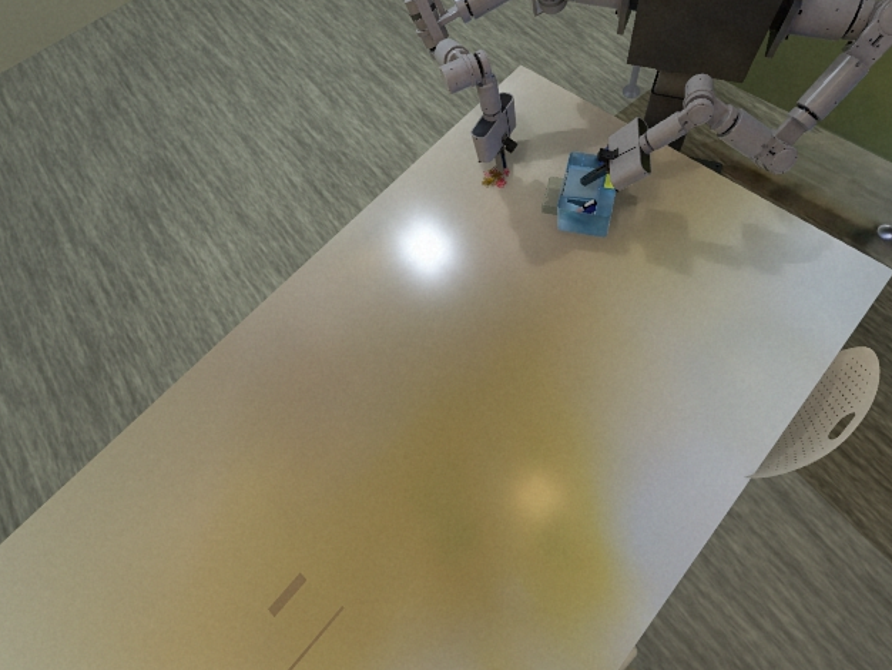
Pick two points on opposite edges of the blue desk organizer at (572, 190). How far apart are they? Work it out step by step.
Actual size ≈ 22.2 cm
Edges: (572, 232), (587, 154)
Size in pixels = √((587 - 572)² + (232 - 154)²) = 79 px
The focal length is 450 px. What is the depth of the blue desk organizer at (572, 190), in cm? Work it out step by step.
Distance from the camera = focal length · actual size / size in pixels = 450 · 22.2 / 79 = 126.5 cm
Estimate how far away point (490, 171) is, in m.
1.36
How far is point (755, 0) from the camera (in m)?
0.97
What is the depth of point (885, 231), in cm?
199.0
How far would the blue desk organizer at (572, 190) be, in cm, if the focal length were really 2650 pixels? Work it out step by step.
Distance from the camera = focal length · actual size / size in pixels = 2650 · 22.2 / 79 = 744.7 cm
